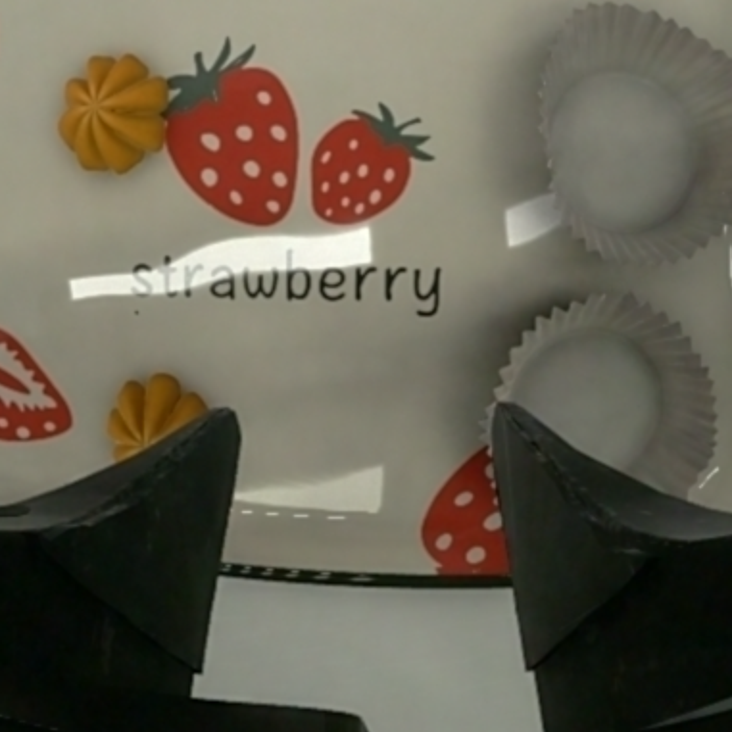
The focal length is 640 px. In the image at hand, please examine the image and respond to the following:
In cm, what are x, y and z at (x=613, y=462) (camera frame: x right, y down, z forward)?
(8.7, 3.6, 21.6)

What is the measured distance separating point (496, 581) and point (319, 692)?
0.325 feet

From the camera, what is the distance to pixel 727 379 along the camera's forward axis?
208mm

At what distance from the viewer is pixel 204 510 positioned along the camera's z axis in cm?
12.5

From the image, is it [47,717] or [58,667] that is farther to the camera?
[58,667]

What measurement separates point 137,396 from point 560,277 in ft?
0.50

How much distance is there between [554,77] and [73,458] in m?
0.22

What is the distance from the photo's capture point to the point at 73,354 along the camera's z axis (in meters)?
0.23

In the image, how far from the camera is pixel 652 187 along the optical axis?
19.6cm

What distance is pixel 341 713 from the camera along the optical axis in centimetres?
3.1

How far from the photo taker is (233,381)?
8.74 inches

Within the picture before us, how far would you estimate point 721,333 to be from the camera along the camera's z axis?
0.676 ft

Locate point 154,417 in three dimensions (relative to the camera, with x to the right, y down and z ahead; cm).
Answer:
(-7.1, 1.9, 21.0)

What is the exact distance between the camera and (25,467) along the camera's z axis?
0.24 m

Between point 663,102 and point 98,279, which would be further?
point 98,279

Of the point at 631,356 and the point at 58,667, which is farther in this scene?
the point at 631,356

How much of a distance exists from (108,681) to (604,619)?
0.230ft
